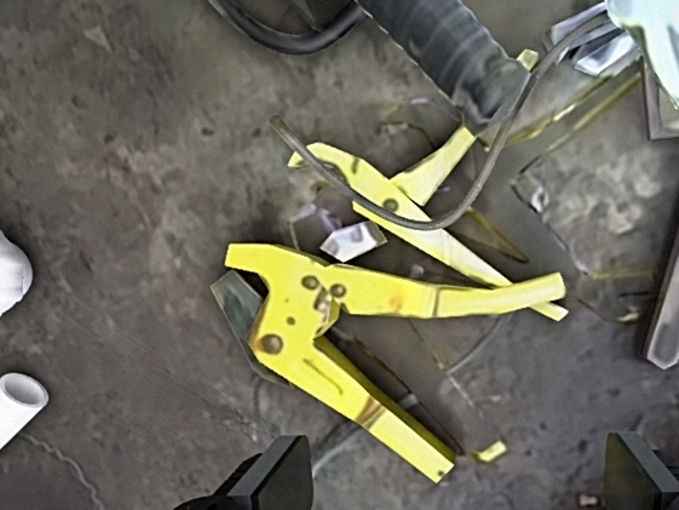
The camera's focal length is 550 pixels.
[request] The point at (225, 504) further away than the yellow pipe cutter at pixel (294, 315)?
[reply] Nope.
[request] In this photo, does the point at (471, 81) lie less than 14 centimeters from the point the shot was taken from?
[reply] Nope.
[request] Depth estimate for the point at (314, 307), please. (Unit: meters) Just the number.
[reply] 0.379
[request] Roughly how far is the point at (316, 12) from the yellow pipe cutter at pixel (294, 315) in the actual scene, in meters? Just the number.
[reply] 0.182
